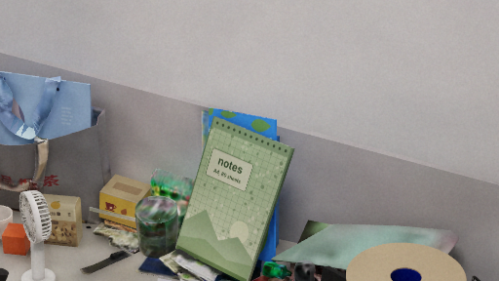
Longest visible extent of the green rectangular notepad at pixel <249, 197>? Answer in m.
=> 0.30 m
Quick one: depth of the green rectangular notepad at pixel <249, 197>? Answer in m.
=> 3.02 m
